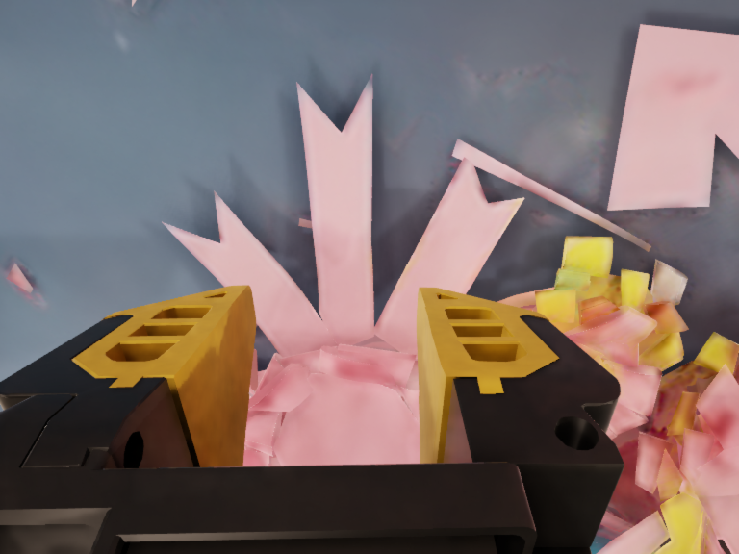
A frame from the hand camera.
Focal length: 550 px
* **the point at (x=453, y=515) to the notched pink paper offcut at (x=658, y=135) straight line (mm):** 178
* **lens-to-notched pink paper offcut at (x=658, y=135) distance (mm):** 192
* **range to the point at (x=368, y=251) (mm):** 218
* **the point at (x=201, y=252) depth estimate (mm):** 219
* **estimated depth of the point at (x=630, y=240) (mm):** 225
